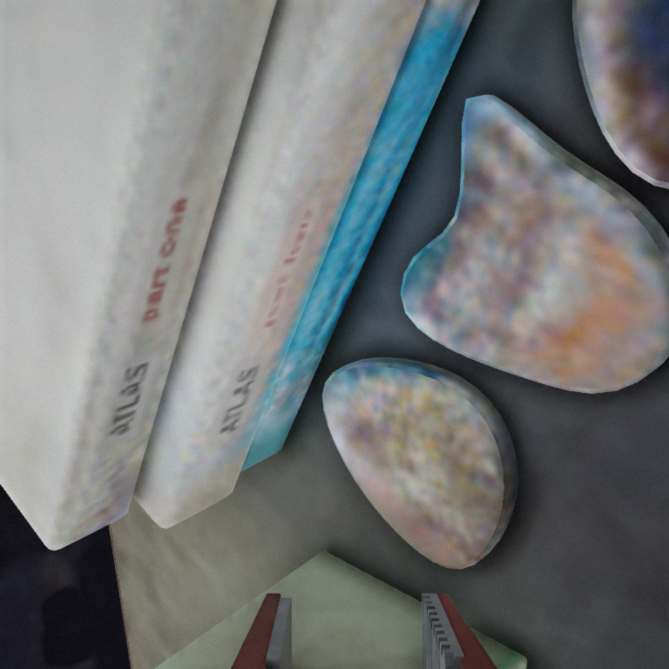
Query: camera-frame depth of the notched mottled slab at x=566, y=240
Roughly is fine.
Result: about 16 cm
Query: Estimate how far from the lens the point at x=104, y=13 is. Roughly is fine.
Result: about 13 cm
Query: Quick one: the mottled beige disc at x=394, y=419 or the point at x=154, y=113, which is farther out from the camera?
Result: the mottled beige disc at x=394, y=419
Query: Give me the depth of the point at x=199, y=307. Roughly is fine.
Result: about 17 cm
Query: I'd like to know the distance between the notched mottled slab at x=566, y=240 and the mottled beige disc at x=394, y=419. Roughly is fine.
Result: about 7 cm
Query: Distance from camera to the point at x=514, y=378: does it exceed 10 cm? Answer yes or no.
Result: yes
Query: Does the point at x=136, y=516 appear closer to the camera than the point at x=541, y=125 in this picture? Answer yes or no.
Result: no
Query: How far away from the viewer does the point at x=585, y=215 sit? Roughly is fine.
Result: about 15 cm
